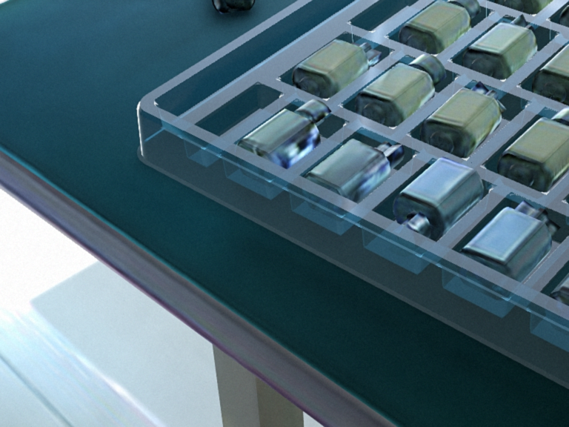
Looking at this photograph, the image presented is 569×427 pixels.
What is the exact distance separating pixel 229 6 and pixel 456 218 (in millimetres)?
175

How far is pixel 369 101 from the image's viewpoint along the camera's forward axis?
37.1 centimetres

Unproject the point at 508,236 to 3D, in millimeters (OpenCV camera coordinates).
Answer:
(68, 7, 307)

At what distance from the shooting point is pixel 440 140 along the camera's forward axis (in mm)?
354

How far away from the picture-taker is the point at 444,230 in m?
0.32

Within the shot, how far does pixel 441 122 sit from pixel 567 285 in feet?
0.29

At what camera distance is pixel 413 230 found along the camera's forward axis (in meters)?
0.32

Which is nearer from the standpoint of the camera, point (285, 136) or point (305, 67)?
point (285, 136)

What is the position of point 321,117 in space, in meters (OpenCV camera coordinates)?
(0.014, -0.035, 0.364)

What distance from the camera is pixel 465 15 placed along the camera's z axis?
41.4 cm

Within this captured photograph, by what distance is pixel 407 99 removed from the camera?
37.0 centimetres

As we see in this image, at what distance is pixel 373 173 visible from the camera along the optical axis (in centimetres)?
33.8

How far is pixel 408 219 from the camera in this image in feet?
1.06

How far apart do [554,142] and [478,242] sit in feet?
0.20

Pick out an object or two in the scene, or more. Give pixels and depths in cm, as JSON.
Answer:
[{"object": "motor", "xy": [441, 128], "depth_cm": 35.4}]

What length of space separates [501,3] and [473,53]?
0.174ft

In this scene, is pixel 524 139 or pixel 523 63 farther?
pixel 523 63
